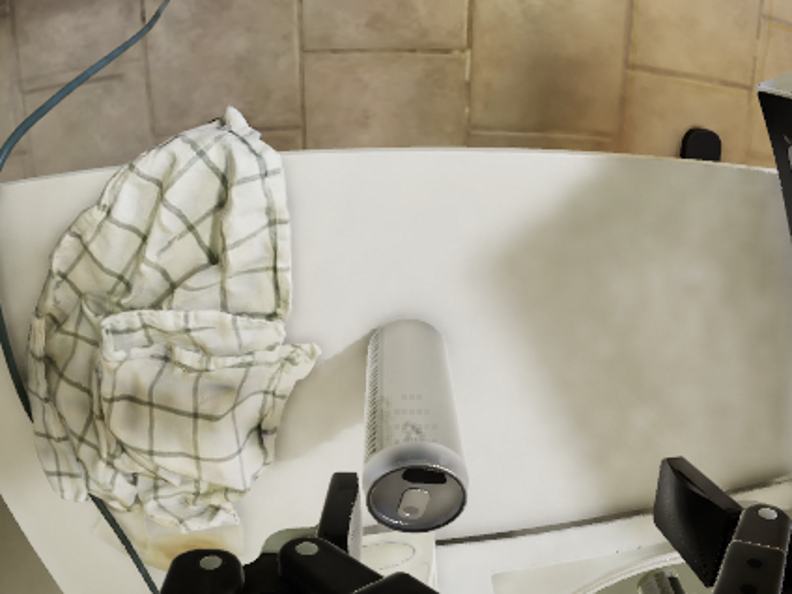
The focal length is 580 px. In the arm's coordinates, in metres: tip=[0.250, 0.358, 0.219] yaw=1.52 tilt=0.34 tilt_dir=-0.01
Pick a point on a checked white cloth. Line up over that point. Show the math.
Checked white cloth: at (195, 217)
Spot straight below the gripper: (438, 215)
Offset right in the image ≈ -0.162 m
Offset up in the image ≈ 0.003 m
Image right, in the arm's axes = (cos(yaw), sin(yaw)) = (cos(1.52), sin(1.52)) = (0.051, 0.999)
Image up, in the arm's axes = (-sin(yaw), cos(yaw)) = (-0.999, 0.051)
Move = offset right · image right + offset up · image up = -0.162 · (0.051, 0.999) + 0.003 · (-0.999, 0.051) = (-0.011, -0.162) m
Target = tip + move = (0.250, 0.358) + (-0.011, -0.162) = (0.239, 0.196) m
Length of the move = √((-0.011)² + (-0.162)²) = 0.162 m
Lined up before moving (within 0.02 m)? 0.162 ≥ 0.02, so no
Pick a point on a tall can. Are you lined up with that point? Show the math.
Tall can: at (417, 471)
Spot straight below the gripper: (438, 215)
Offset right in the image ≈ -0.021 m
Offset up in the image ≈ -0.084 m
Image right, in the arm's axes = (cos(yaw), sin(yaw)) = (cos(1.52), sin(1.52)) = (0.051, 0.999)
Image up, in the arm's axes = (-sin(yaw), cos(yaw)) = (-0.999, 0.051)
Move = offset right · image right + offset up · image up = -0.021 · (0.051, 0.999) + (-0.084) · (-0.999, 0.051) = (0.083, -0.025) m
Target = tip + move = (0.250, 0.358) + (0.083, -0.025) = (0.333, 0.333) m
Length of the move = √(0.083² + (-0.025)²) = 0.087 m
Lined up (within 0.02 m)? 0.087 ≥ 0.02, so no
